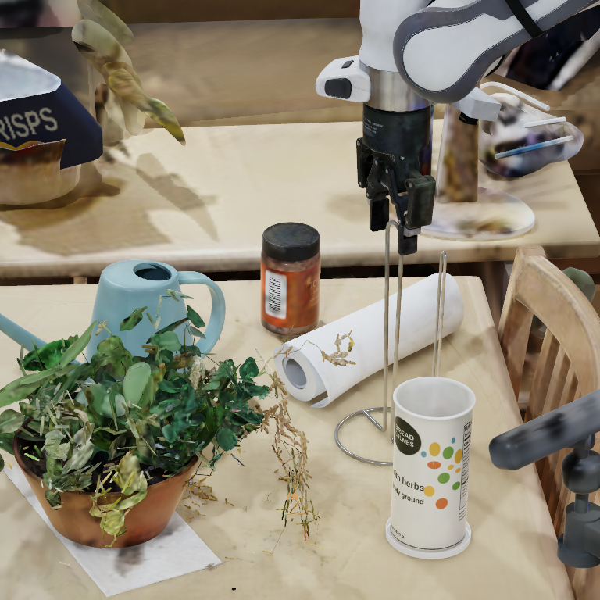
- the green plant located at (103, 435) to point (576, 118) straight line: 2.1 metres
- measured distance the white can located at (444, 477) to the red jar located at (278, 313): 0.5 metres
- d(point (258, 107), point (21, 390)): 1.9 metres
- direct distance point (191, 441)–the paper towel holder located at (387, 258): 0.4 metres
